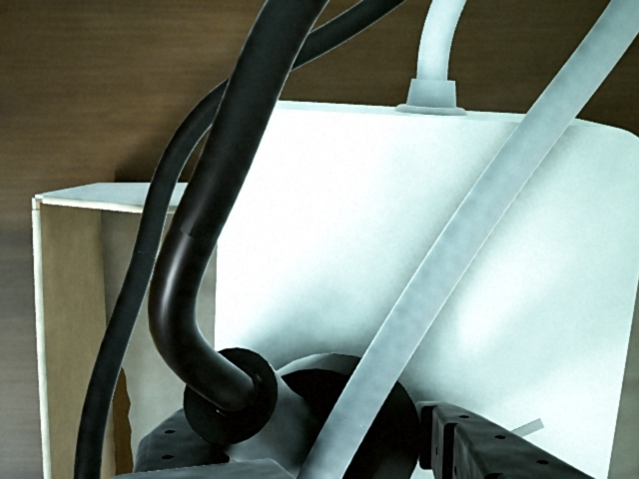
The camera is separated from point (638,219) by 0.137 m.
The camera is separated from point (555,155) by 0.134 m.
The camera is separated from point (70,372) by 0.190 m.
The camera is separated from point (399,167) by 0.135 m.
